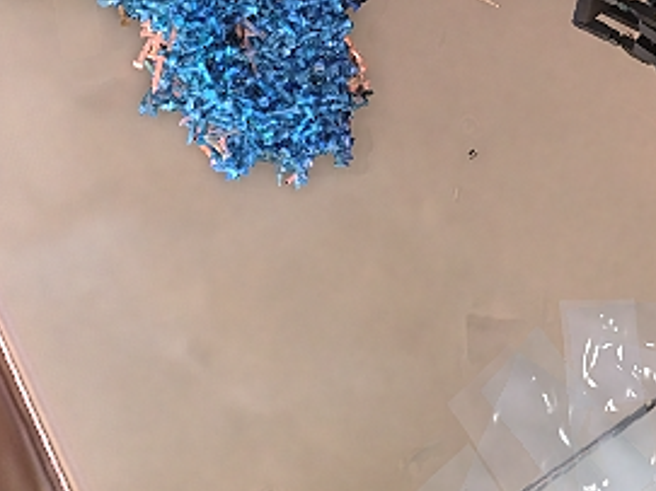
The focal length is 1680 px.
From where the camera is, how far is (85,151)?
3.394 ft

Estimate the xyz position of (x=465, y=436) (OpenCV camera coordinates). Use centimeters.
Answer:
(9.4, 13.0, 115.4)

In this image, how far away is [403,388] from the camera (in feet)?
3.715

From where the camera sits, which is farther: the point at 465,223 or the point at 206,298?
the point at 465,223

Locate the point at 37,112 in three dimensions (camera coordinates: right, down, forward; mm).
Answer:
(-176, -81, 1021)

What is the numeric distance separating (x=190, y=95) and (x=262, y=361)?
6.91 inches

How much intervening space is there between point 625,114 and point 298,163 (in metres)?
0.294

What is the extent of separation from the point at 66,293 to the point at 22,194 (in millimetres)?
65

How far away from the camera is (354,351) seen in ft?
3.662

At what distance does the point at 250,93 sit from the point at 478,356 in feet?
0.804

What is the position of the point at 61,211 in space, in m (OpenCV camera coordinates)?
(-0.161, -0.021, 1.022)

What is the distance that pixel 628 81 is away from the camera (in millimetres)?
1263

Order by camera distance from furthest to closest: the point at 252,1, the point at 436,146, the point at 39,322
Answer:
1. the point at 436,146
2. the point at 252,1
3. the point at 39,322

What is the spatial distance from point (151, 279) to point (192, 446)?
0.106m

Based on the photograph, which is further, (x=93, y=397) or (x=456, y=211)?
(x=456, y=211)

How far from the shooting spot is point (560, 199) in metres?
1.218

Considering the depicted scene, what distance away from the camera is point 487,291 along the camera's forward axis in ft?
3.859

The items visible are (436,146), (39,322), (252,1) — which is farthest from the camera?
(436,146)

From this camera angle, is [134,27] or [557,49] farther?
[557,49]

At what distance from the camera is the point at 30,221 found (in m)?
1.012

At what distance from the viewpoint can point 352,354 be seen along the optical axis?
111.5 cm

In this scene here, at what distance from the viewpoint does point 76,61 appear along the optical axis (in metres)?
1.037

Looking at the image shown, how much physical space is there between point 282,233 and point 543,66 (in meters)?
0.257
